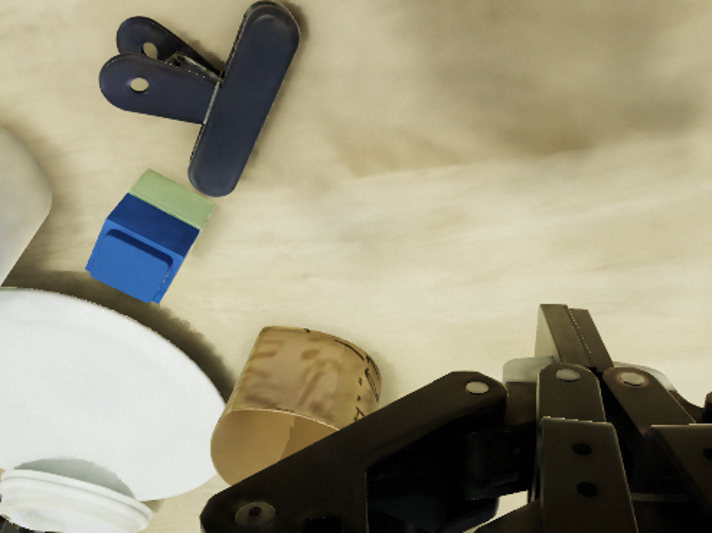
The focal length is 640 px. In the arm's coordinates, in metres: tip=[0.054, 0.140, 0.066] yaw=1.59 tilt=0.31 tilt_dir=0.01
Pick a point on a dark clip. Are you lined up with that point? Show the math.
Dark clip: at (251, 56)
Where the gripper would land: (528, 141)
Offset right in the picture ≈ -0.104 m
Offset up in the picture ≈ 0.038 m
Picture right, in the arm's axes = (cos(yaw), sin(yaw)) = (cos(1.59), sin(1.59)) = (-0.019, 1.000)
Picture up, in the arm's axes = (-sin(yaw), cos(yaw)) = (-1.000, -0.019)
Move = offset right × picture right + offset up × picture up = -0.104 × (-0.019, 1.000) + 0.038 × (-1.000, -0.019) = (-0.036, -0.105) m
Goal = tip + move = (0.054, 0.140) + (-0.036, -0.105) = (0.018, 0.035) m
Distance to move = √((-0.036)² + (-0.105)²) = 0.111 m
Lined up (within 0.02 m)? 0.111 ≥ 0.02, so no
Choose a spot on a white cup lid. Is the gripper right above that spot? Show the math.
White cup lid: at (20, 487)
Where the gripper would land: (528, 141)
Offset right in the picture ≈ -0.283 m
Offset up in the picture ≈ -0.219 m
Picture right, in the arm's axes = (cos(yaw), sin(yaw)) = (cos(1.59), sin(1.59)) = (-0.019, 1.000)
Picture up, in the arm's axes = (-sin(yaw), cos(yaw)) = (-1.000, -0.019)
Move = offset right × picture right + offset up × picture up = -0.283 × (-0.019, 1.000) + (-0.219) × (-1.000, -0.019) = (0.224, -0.279) m
Goal = tip + move = (0.054, 0.140) + (0.224, -0.279) = (0.278, -0.139) m
Distance to move = √(0.224² + (-0.279)²) = 0.358 m
Lined up (within 0.02 m)? 0.358 ≥ 0.02, so no
